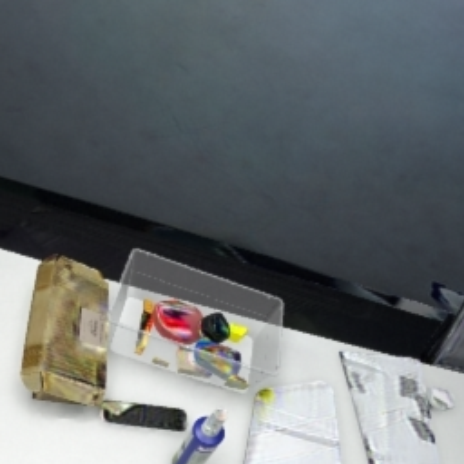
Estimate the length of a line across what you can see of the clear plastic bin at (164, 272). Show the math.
Real size ≈ 32.8 cm
Edges: (114, 296), (280, 352)
Size in the image = sqrt((280 - 114)^2 + (352 - 296)^2) = 175 px
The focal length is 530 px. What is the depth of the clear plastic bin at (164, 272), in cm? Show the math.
Depth = focal length * real size / size in the image = 530 * 32.8 / 175 = 99.3 cm
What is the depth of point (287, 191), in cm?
221.1
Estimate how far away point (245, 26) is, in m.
1.726
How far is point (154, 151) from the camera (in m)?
2.086
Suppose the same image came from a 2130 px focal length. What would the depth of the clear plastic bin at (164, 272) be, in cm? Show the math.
Depth = focal length * real size / size in the image = 2130 * 32.8 / 175 = 399.2 cm
